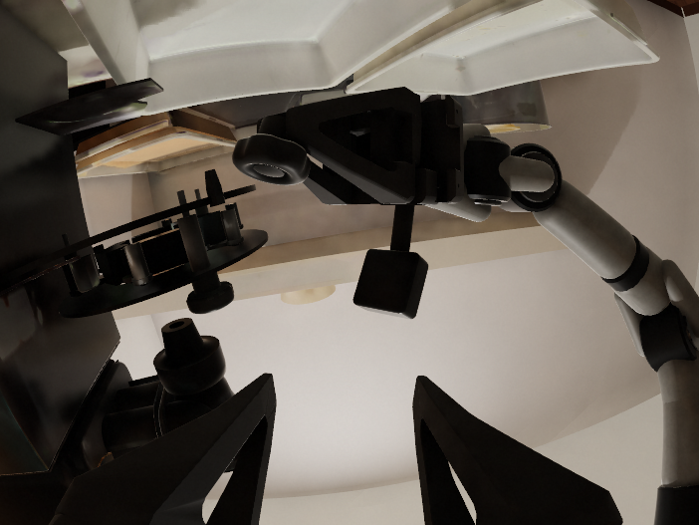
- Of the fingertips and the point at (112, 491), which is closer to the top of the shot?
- The fingertips
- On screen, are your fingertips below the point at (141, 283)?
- Yes
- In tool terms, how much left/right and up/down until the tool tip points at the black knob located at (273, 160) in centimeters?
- Left: 3.0 cm; up: 6.9 cm
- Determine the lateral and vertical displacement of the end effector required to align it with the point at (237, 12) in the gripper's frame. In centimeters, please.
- Left: 13.8 cm; up: 24.5 cm
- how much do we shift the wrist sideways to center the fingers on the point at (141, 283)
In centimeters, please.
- Left: 13.4 cm
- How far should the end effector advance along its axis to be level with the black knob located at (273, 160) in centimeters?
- About 5.3 cm
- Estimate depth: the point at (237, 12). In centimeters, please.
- About 31.8 cm
